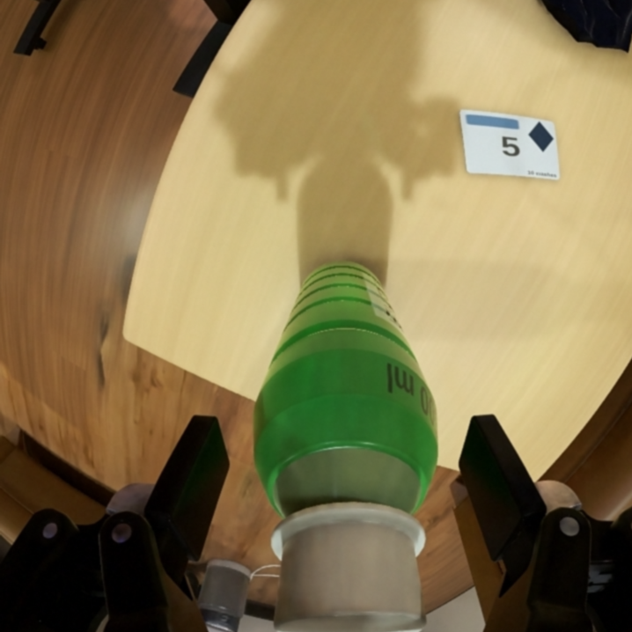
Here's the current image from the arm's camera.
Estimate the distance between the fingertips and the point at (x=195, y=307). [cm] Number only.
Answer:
19.1
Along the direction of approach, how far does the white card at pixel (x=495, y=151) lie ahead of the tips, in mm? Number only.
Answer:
152
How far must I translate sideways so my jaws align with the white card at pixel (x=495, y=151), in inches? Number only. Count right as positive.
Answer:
4.5
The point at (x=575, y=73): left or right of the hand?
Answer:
right
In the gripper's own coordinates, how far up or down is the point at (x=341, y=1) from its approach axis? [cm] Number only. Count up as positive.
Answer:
22.8
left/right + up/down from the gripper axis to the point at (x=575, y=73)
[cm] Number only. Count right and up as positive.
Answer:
[20.0, 20.3]
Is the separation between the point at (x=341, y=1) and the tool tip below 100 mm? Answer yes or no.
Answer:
no
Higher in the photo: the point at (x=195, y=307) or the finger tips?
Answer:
the point at (x=195, y=307)
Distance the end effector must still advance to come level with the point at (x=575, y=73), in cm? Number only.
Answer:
15.6
